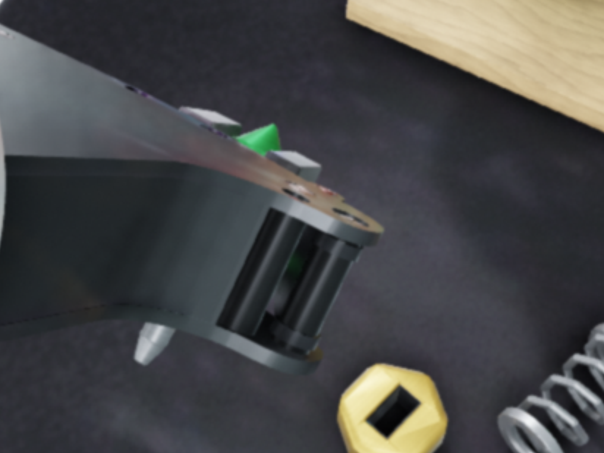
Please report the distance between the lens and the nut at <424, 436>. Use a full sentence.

Measured from the camera, the nut at <424, 436> is 34.1 centimetres away.

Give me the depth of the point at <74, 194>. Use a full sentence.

The depth of the point at <74, 194> is 16.4 centimetres.

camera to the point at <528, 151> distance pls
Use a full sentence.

Seen from the camera, the point at <528, 151> lies at a depth of 39.5 centimetres.

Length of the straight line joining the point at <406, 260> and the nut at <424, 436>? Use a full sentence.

The distance separating the point at <406, 260> and the nut at <424, 436> is roughly 5.7 centimetres.

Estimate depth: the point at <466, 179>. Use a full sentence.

The camera sees the point at <466, 179> at a depth of 39.0 centimetres.

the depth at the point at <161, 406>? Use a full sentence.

The point at <161, 406> is at a depth of 35.6 centimetres.

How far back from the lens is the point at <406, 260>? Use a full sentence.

The z-distance from the camera to the point at <406, 260> is 37.8 centimetres.

